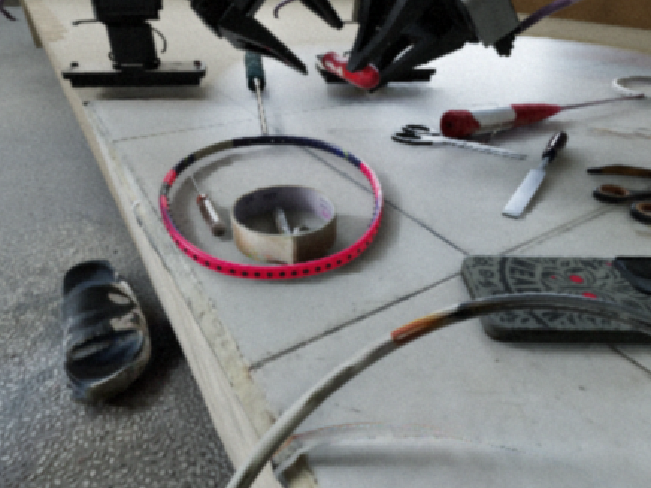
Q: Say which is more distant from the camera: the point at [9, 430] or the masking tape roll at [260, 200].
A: The point at [9, 430].
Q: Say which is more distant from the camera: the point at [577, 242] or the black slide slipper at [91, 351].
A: The black slide slipper at [91, 351].
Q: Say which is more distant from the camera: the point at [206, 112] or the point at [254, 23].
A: The point at [206, 112].
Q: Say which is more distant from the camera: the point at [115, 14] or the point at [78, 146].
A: The point at [78, 146].
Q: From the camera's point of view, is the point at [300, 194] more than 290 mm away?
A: Yes.
